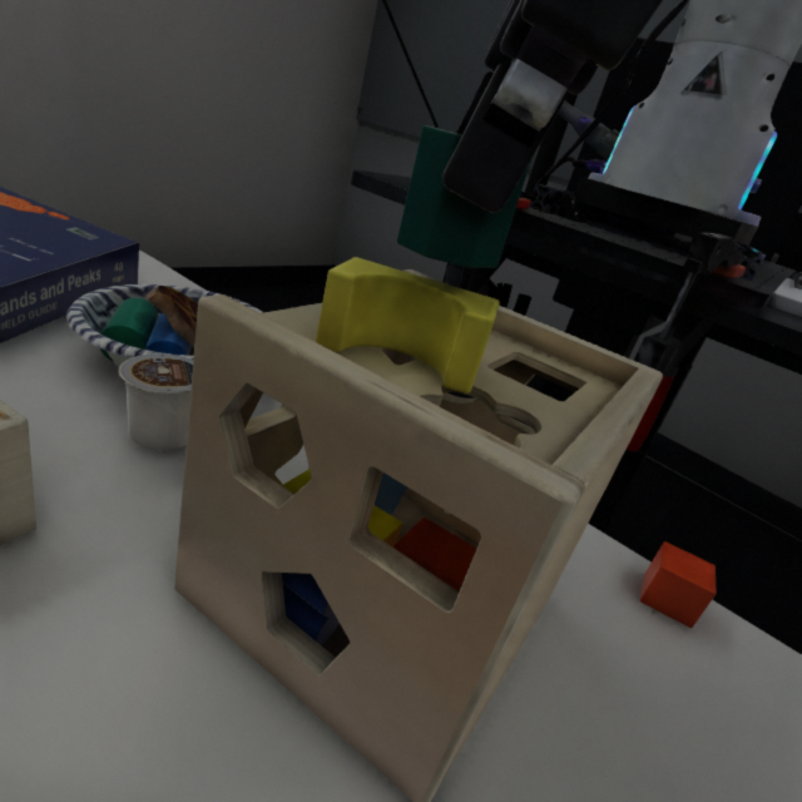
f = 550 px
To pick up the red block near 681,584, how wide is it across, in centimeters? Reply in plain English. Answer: In reality, the red block near 681,584 is 4 centimetres wide.
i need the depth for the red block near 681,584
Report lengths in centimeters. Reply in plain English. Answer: Along the camera's viewing axis, the red block near 681,584 is 31 centimetres out.
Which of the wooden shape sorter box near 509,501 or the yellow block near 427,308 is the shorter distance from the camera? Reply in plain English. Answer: Between the wooden shape sorter box near 509,501 and the yellow block near 427,308, the one closer to the camera is the wooden shape sorter box.
